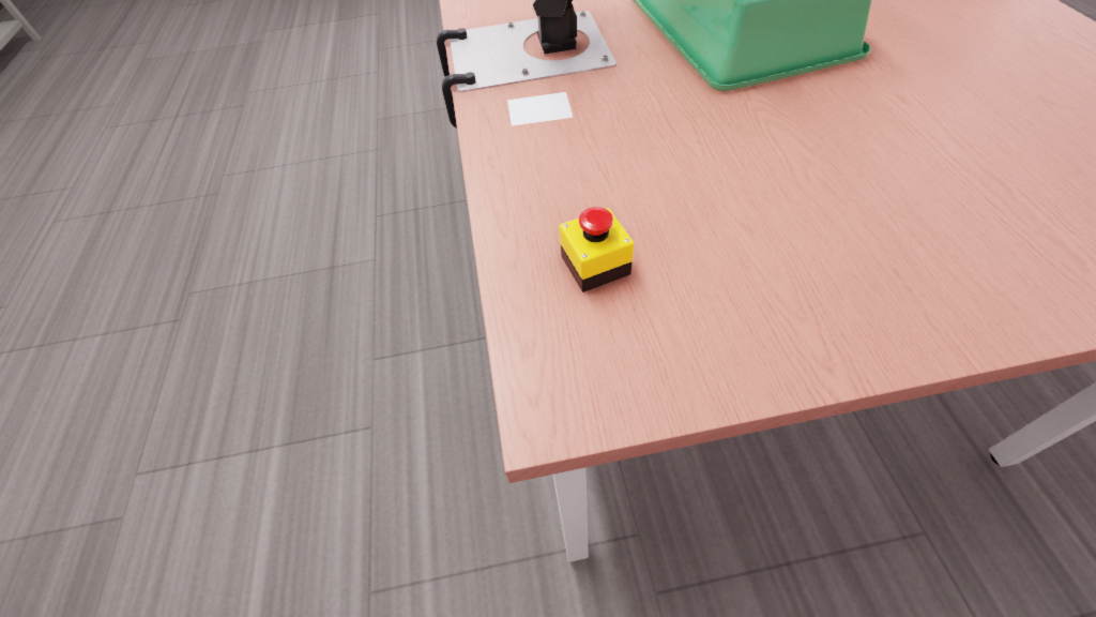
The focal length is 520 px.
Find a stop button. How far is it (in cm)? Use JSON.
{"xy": [592, 250], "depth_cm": 60.5}
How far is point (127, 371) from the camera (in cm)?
152.3
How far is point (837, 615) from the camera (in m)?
1.05
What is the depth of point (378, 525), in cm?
121.6
